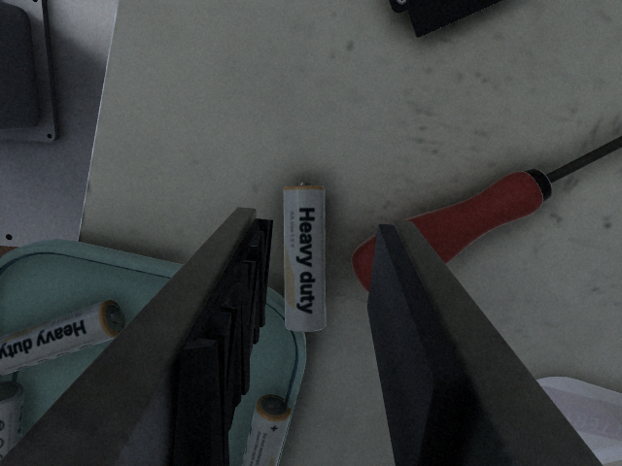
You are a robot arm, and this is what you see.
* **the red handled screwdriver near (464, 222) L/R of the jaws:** right
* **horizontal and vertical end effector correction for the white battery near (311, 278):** left by 0.00m / down by 0.03m
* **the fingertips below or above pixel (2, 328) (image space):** above
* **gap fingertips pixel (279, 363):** 0.10m
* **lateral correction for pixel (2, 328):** left by 0.12m
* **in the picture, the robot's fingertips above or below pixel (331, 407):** above
